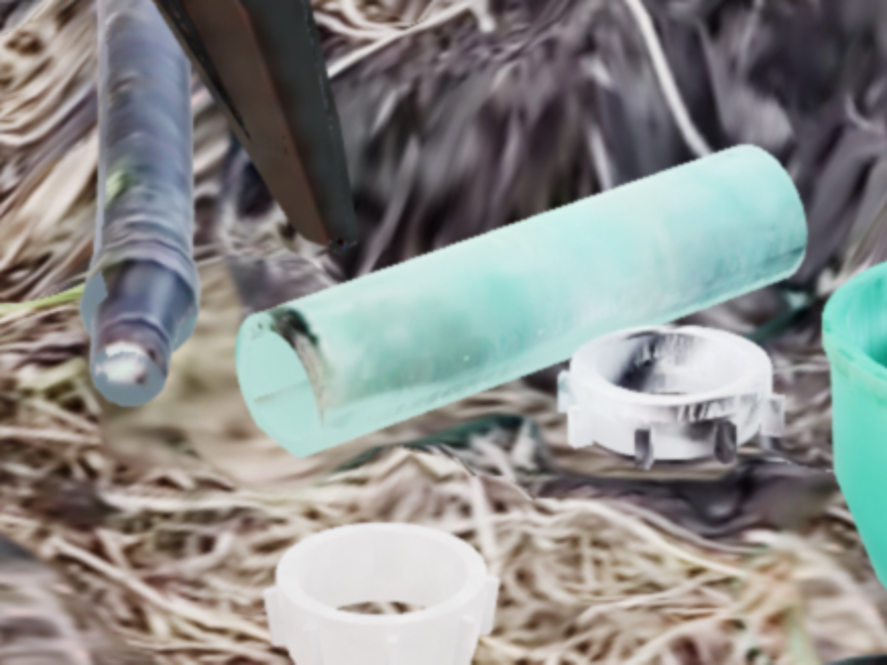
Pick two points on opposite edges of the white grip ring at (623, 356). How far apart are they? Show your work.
Actual span: about 3.9 cm
Opposite edges: (559, 402), (771, 390)
Span in the image = sqrt((771 - 559)^2 + (402 - 390)^2) = 212 px
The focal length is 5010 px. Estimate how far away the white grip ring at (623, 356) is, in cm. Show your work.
Distance from the camera = focal length * actual span / span in the image = 5010 * 3.9 / 212 = 92.2 cm
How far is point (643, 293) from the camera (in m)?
0.895
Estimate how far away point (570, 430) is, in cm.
87.1
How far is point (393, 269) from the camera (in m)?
0.876
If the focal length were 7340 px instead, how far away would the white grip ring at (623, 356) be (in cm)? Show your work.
Distance from the camera = focal length * actual span / span in the image = 7340 * 3.9 / 212 = 135.0 cm
